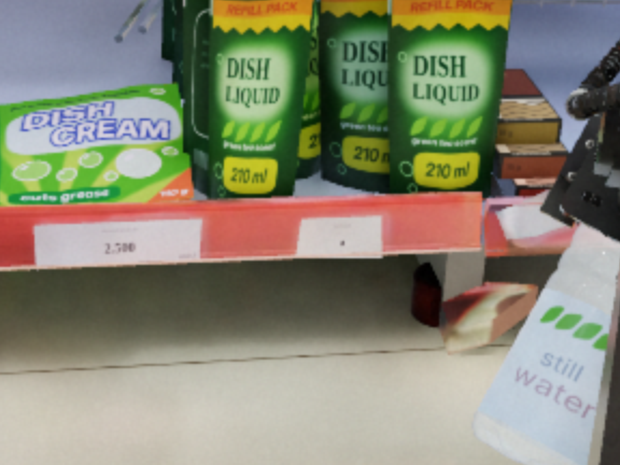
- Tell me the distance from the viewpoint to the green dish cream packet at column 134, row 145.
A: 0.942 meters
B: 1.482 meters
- A
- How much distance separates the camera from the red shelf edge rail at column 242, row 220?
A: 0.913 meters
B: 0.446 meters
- A
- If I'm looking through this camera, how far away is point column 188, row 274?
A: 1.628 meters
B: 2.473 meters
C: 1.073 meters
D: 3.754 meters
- C
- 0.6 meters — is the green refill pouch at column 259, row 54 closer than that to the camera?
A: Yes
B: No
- B
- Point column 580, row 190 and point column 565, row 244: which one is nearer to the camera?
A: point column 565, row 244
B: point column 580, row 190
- B
